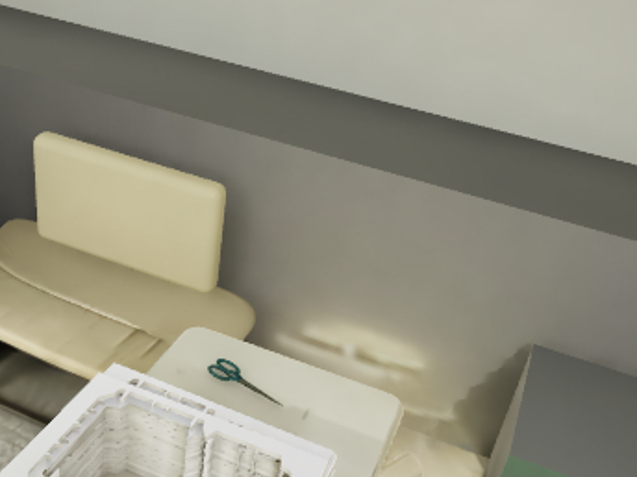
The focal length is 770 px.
Query: how far away is the beige seat near (141,237) from the spot at pixel (206,280)
I need it in centimeters. Answer in JSON.
Result: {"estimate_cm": 26}
Query: What distance is the beige seat near (141,237) from the camera at, in centimeters? Answer in JSON.
Result: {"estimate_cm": 254}
Query: Could you tell me how far apart the spot at pixel (180,235) and the spot at pixel (158,220) really are, in centimeters? Answer in JSON.
Result: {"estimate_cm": 9}
Query: From this vantage point, how far off is the spot at pixel (80,228), in centimeters? Answer in JSON.
Result: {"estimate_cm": 261}
